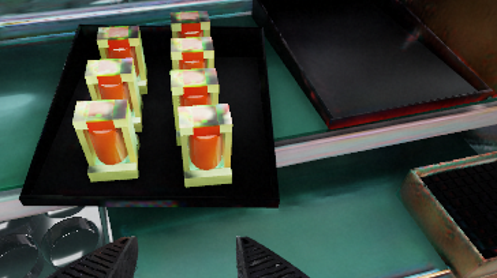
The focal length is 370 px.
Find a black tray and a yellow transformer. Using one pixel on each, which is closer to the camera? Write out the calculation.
Black tray: at (366, 67), depth ~ 35.3 cm
Yellow transformer: at (108, 134), depth ~ 22.7 cm
Depths: 22.7 < 35.3
Closer: yellow transformer
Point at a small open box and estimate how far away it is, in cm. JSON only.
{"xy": [462, 266], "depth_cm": 39.9}
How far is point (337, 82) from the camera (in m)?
0.337
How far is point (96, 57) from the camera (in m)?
0.357
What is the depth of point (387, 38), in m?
0.388
